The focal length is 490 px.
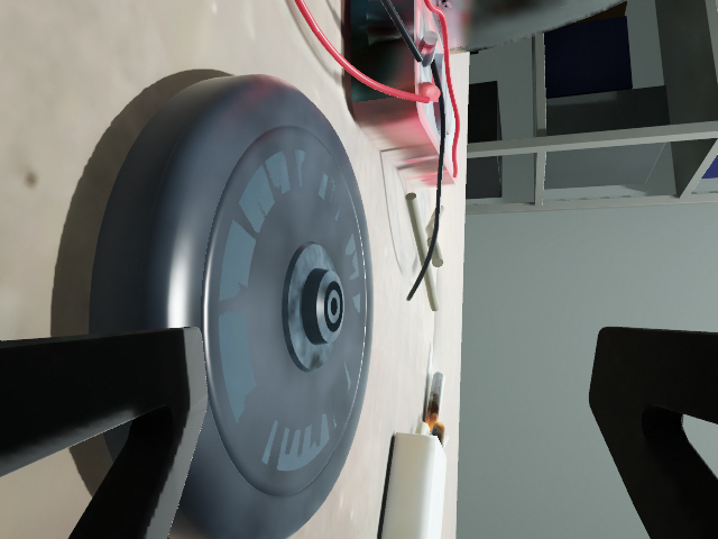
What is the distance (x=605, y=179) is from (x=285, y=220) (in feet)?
5.183

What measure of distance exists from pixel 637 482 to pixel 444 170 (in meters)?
0.318

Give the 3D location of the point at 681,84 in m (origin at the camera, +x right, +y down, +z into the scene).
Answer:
(0.974, -0.557, 1.470)

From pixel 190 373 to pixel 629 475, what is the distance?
66mm

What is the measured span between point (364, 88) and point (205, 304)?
19.1 cm

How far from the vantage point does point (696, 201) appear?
1.493 m

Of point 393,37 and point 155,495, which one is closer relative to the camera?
point 155,495

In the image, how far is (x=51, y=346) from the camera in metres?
0.042

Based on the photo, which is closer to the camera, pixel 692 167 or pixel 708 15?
pixel 708 15

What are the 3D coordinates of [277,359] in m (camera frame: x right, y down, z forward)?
(-0.025, 0.027, 0.147)

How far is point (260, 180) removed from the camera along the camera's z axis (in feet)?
0.463

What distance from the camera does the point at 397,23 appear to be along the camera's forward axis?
0.793ft

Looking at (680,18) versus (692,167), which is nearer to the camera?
(692,167)

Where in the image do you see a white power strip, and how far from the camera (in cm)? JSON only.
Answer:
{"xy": [419, 490], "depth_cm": 32.6}

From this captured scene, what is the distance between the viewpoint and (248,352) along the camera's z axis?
13.3 centimetres

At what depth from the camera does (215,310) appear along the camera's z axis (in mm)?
119

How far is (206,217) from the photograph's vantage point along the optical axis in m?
0.116

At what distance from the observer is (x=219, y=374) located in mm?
120
